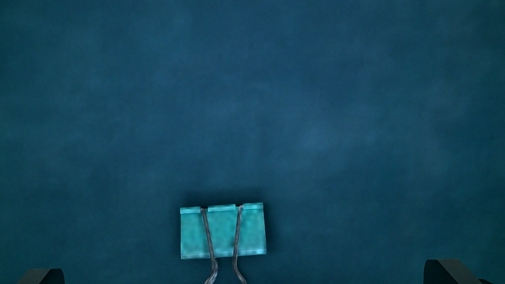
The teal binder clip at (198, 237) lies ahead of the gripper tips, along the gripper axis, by 7.4 centimetres.
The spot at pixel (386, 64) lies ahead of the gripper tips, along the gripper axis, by 8.6 centimetres.
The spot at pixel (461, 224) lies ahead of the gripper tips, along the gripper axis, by 8.7 centimetres.
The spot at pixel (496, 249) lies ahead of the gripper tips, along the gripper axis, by 8.7 centimetres.
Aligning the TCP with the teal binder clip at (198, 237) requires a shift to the left.
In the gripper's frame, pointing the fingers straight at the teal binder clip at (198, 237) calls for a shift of 1.7 centimetres to the left and 1.2 centimetres down.
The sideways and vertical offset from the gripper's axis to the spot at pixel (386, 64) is 5.5 centimetres to the right and 5.2 centimetres up.
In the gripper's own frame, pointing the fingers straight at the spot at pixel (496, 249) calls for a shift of 10.3 centimetres to the right and 2.3 centimetres down.
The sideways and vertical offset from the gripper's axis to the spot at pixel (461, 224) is 8.7 centimetres to the right and 1.2 centimetres down.
